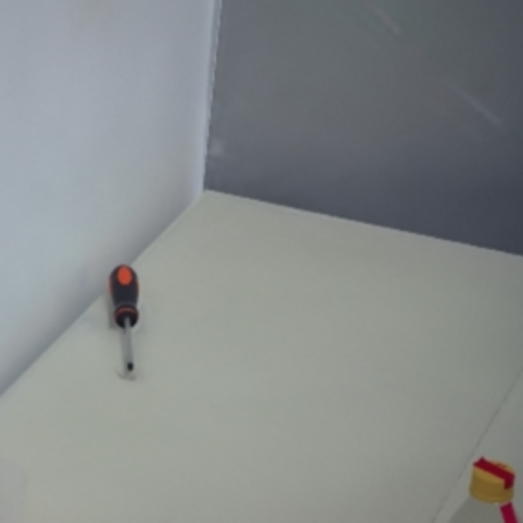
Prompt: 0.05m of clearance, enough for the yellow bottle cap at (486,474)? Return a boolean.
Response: True

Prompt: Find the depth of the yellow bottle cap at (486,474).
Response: 1.56m

